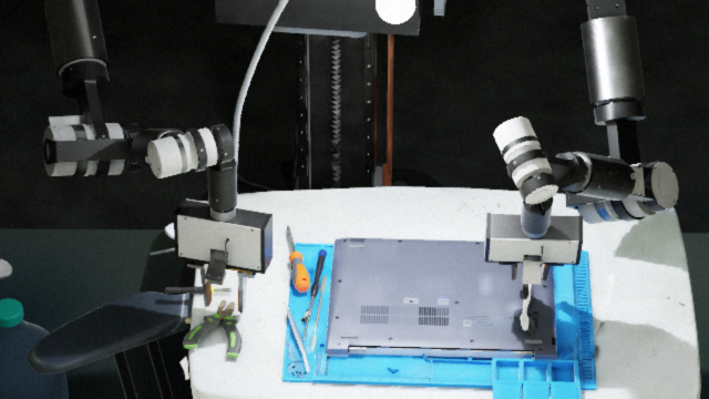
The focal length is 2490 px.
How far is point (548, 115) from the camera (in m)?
5.357
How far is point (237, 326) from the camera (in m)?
3.822
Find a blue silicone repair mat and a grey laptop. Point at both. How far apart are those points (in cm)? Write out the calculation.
Blue silicone repair mat: pixel (527, 372), depth ≈ 374.3 cm
Grey laptop: pixel (377, 350), depth ≈ 376.5 cm
Difference in the image plane ≈ 22.8 cm
Depth difference = 376.5 − 374.3 = 2.2 cm
Straight-line distance = √(difference in the image plane² + depth difference²) = √(22.8² + 2.2²) = 22.9 cm
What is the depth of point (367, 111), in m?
4.438
